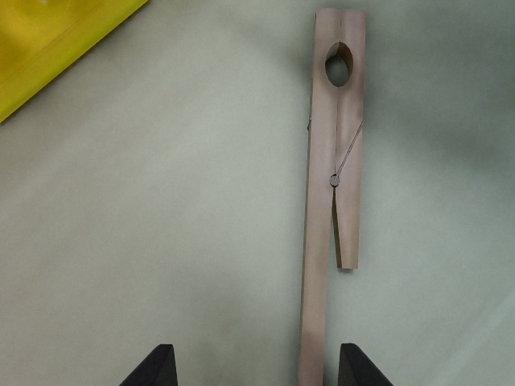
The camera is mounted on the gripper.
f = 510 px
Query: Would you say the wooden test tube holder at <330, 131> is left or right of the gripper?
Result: right
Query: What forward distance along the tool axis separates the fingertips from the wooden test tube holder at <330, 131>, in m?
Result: 0.086 m
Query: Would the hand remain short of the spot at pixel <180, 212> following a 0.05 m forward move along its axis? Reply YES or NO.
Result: YES
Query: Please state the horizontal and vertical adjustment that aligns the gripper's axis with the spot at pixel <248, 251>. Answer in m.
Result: left by 0.004 m; down by 0.019 m
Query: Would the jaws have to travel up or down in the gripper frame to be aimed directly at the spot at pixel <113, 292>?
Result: down
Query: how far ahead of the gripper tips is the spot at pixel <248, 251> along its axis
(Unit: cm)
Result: 7.4 cm
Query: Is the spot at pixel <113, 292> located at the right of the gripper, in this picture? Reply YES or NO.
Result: NO
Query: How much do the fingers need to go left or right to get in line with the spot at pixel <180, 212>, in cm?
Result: left by 2.8 cm
